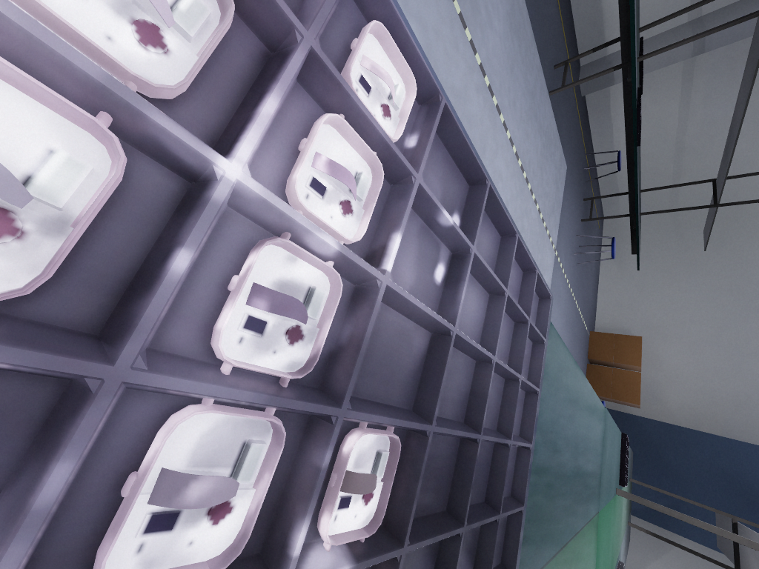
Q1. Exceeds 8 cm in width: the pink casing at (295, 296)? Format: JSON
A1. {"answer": false}

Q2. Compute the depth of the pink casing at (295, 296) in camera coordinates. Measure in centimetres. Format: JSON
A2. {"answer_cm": 11.1}

